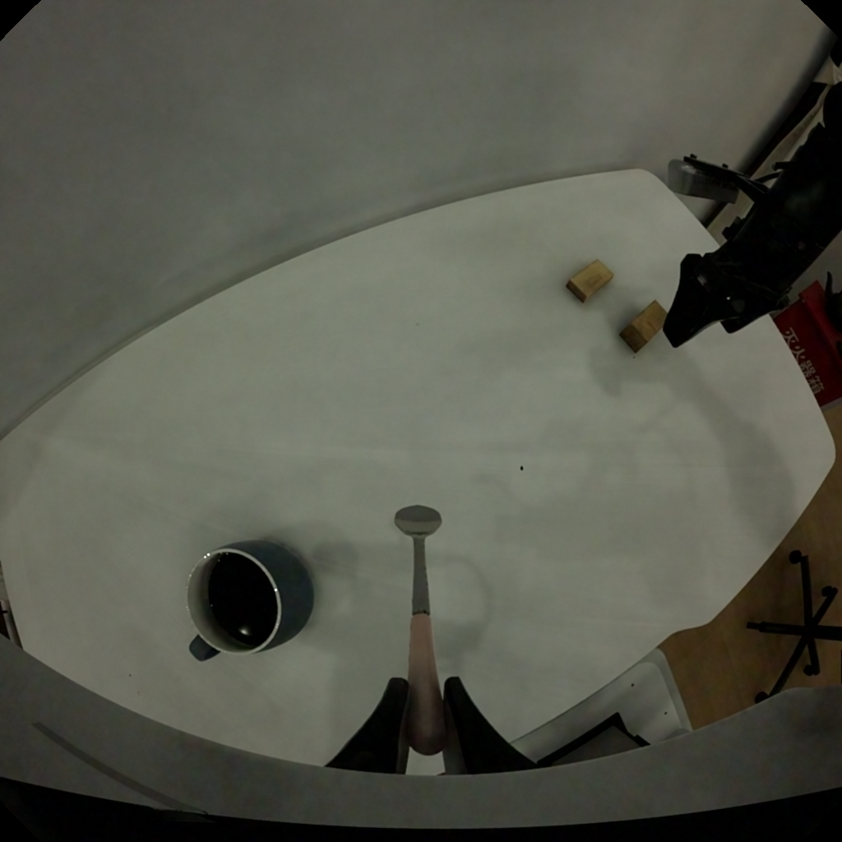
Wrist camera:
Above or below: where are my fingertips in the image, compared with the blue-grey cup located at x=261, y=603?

below

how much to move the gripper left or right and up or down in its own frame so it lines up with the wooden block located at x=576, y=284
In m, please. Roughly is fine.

0.18 metres right; 0.24 metres up

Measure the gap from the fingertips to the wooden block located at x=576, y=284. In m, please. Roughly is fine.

about 0.42 metres

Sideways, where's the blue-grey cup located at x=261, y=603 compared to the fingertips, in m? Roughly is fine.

0.13 metres left

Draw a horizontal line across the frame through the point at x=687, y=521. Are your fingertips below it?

yes

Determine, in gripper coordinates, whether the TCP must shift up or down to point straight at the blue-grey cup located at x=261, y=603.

down

